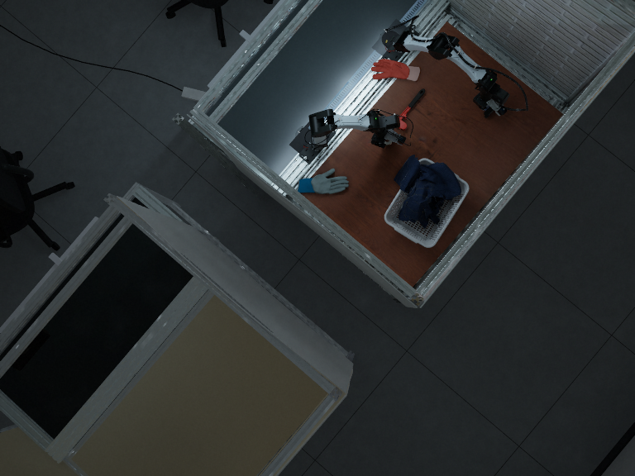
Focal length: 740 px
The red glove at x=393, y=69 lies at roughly 3.51 m from the camera.
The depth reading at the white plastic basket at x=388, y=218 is 3.39 m.
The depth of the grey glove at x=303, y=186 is 3.50 m.
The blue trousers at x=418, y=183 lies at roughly 3.35 m from the camera.
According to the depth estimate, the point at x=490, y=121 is 3.48 m from the camera.
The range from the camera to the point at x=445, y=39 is 3.16 m.
